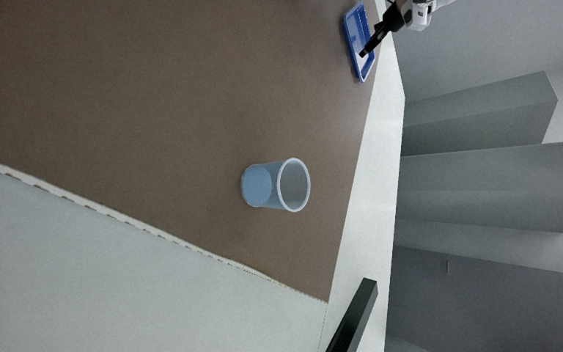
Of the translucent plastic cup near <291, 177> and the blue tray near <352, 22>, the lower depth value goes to the translucent plastic cup.
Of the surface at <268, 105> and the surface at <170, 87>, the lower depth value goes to the surface at <170, 87>.
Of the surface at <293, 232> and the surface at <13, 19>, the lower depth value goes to the surface at <13, 19>.
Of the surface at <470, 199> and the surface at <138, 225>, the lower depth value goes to the surface at <138, 225>.
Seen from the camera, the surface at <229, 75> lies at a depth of 0.35 metres.
